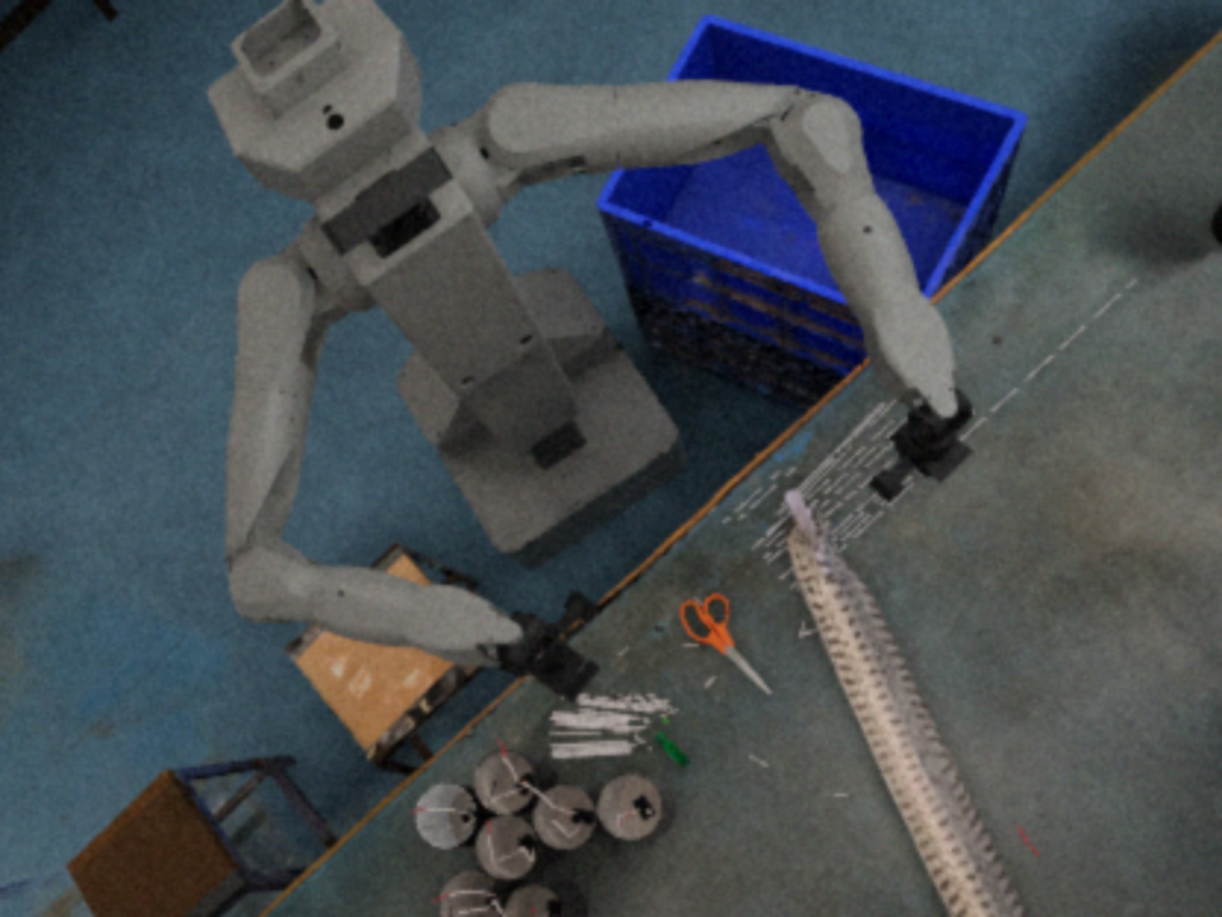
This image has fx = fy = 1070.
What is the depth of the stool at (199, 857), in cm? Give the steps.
Real size ≈ 30.7 cm
Opposite edges: (139, 793), (240, 901)
Apparent size = sqrt((240 - 139)^2 + (901 - 793)^2) = 148 px
Distance from the camera = focal length * real size / apparent size = 1070 * 30.7 / 148 = 222.0 cm
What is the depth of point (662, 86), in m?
1.522
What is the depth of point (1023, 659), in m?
1.605
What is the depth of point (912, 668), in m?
1.642
